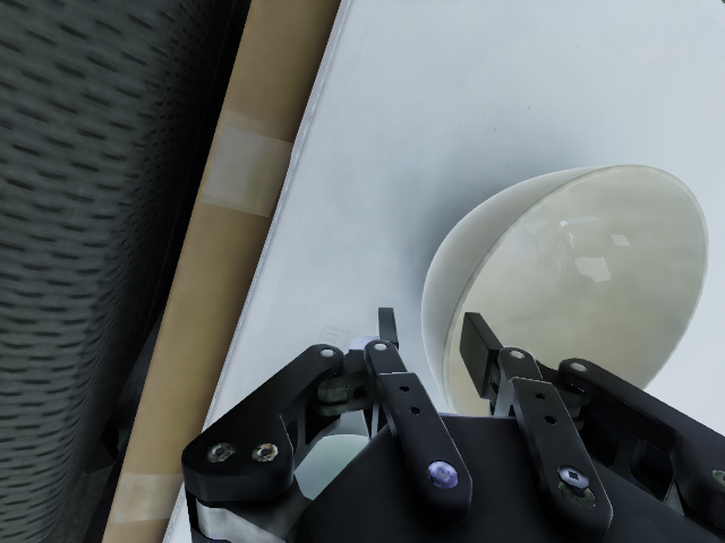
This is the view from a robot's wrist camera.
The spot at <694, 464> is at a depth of 3.1in.
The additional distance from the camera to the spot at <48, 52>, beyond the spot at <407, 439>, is 3.7in.
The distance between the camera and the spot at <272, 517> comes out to 2.9in.
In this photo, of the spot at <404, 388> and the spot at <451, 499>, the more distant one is the spot at <404, 388>.
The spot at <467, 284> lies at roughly 5.4in from the camera.
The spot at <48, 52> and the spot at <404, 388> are 8.9in apart.
